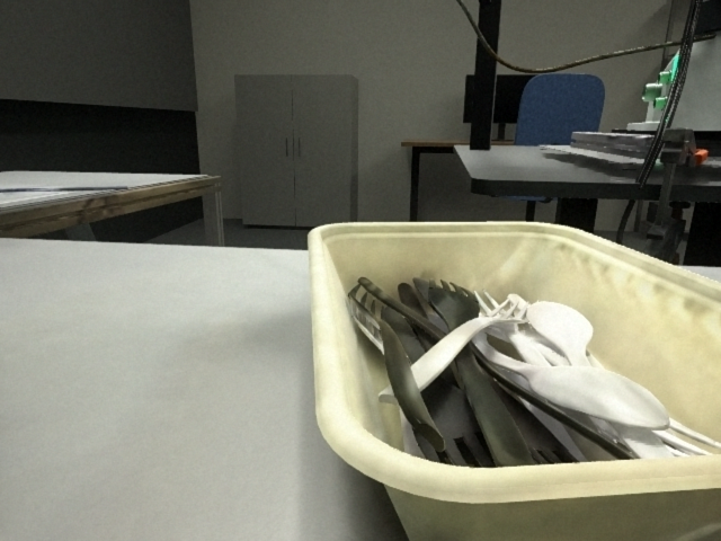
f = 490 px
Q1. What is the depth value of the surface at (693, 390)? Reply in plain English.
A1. That's 173 mm.

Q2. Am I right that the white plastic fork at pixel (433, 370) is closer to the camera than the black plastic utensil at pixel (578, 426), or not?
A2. No.

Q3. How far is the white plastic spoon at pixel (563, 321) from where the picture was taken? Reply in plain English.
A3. 210 mm from the camera.

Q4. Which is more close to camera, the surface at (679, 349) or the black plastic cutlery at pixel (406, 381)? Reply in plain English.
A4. Closer: the black plastic cutlery at pixel (406, 381)

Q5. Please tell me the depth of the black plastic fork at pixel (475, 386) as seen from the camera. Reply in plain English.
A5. The black plastic fork at pixel (475, 386) sits about 147 mm away.

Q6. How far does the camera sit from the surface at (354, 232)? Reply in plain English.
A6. The surface at (354, 232) sits about 281 mm away.

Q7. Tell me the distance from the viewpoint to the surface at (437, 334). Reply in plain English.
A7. That's 198 mm.

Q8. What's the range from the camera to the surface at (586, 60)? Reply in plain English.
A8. Somewhere near 542 mm.

